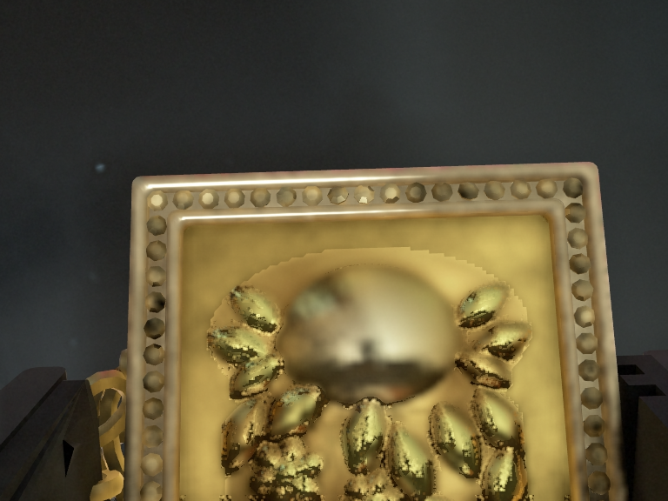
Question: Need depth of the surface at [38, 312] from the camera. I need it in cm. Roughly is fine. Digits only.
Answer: 14

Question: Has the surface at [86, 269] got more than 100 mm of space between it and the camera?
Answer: yes

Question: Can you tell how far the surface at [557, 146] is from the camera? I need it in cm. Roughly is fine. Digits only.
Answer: 15

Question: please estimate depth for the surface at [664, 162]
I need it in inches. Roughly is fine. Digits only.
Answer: 6

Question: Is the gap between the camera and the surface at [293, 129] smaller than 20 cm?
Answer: yes

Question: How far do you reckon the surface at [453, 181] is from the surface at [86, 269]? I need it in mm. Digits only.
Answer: 101

